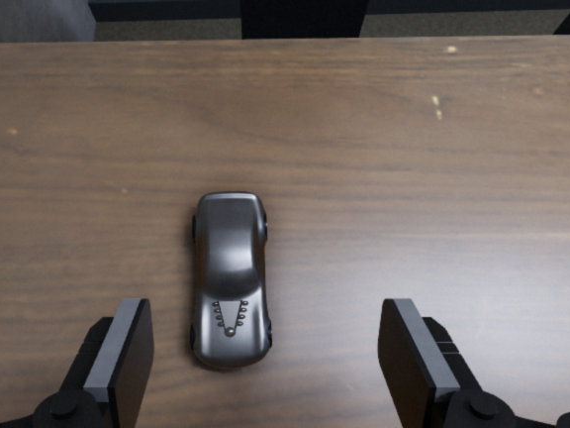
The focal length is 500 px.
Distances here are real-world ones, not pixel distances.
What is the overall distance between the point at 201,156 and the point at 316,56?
0.264ft

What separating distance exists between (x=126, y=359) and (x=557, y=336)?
0.602 feet

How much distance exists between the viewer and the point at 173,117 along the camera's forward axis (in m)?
0.243

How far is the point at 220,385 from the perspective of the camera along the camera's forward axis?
202mm

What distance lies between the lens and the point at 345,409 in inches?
7.94

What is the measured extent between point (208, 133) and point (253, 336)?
0.102m

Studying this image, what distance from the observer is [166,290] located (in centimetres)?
21.4

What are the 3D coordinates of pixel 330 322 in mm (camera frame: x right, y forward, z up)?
(19, 213, -46)

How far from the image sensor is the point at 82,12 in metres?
1.213

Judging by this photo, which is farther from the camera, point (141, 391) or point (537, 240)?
point (537, 240)

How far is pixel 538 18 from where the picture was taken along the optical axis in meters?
1.377

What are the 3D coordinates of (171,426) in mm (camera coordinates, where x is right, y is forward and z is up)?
(-45, 196, -85)

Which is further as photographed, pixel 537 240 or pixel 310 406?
pixel 537 240

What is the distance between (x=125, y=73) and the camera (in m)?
0.250

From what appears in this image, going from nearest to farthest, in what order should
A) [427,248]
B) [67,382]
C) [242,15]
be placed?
[67,382]
[427,248]
[242,15]

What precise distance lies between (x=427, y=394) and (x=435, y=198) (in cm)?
14.0

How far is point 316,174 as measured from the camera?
0.774ft
